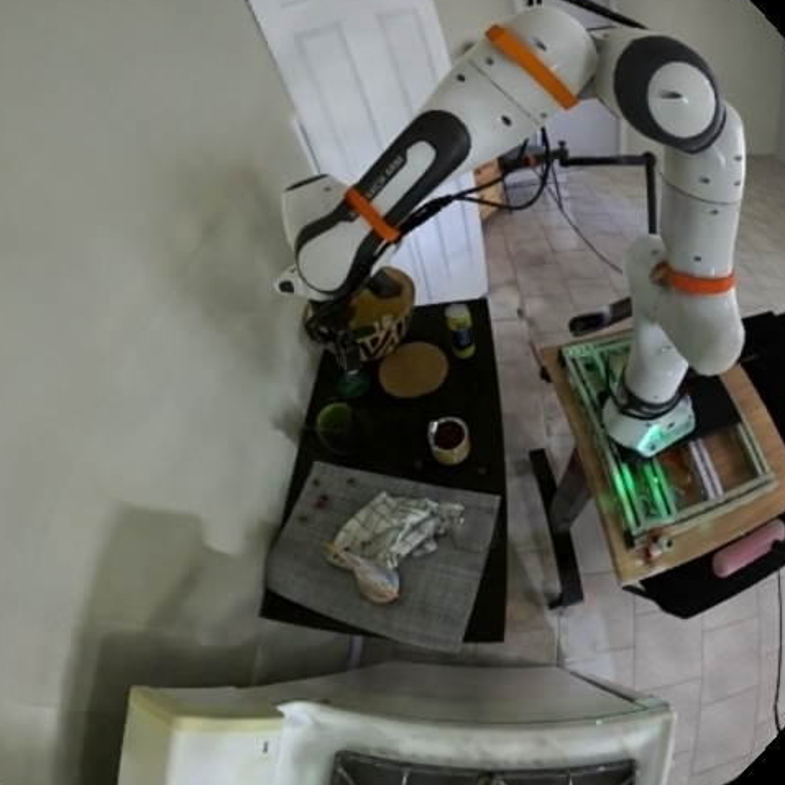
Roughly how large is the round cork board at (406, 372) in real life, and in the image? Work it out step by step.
Real size ≈ 17.9 cm
Endpoints: (381, 383), (444, 357)
Apparent size = √((444 − 381)² + (383 − 357)²) = 68 px
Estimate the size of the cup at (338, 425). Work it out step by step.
Real size ≈ 12.2 cm
Endpoints: (321, 408), (359, 446)
Apparent size = √((359 − 321)² + (446 − 408)²) = 54 px
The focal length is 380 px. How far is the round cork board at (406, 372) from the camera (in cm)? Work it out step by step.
Depth = focal length × real size / apparent size = 380 × 17.9 / 68 = 100.0 cm
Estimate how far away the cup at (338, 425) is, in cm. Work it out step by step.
Depth = focal length × real size / apparent size = 380 × 12.2 / 54 = 85.9 cm
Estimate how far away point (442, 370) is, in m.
0.94
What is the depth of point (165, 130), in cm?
51.9
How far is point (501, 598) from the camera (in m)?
0.58
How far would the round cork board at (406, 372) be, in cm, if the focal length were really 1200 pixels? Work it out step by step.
Depth = focal length × real size / apparent size = 1200 × 17.9 / 68 = 315.9 cm
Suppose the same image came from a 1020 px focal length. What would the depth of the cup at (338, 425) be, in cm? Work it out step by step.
Depth = focal length × real size / apparent size = 1020 × 12.2 / 54 = 230.4 cm
